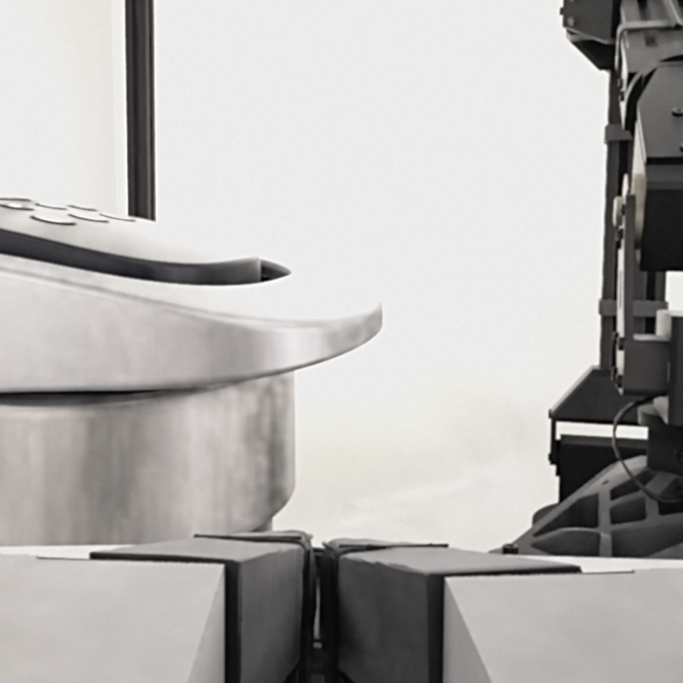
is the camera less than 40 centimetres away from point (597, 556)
yes
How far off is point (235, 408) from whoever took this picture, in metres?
0.18 metres
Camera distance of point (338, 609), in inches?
4 inches
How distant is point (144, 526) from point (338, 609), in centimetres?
7 centimetres
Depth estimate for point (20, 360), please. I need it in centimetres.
16 centimetres
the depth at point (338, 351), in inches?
7 inches
